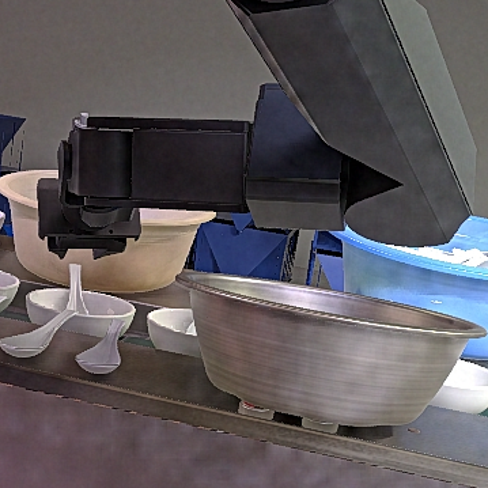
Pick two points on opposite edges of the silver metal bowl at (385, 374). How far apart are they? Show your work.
Actual size ≈ 20.0 cm
Edge pixels: (196, 329), (446, 379)
Apparent size = √((446 − 196)² + (379 − 329)²) = 255 px
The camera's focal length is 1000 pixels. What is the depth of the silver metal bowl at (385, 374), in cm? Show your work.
Depth = focal length × actual size / apparent size = 1000 × 20.0 / 255 = 78.4 cm
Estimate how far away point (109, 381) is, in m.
0.845
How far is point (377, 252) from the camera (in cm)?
108.9
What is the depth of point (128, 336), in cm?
116.0
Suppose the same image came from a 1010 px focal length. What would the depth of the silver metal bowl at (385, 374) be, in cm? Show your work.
Depth = focal length × actual size / apparent size = 1010 × 20.0 / 255 = 79.2 cm
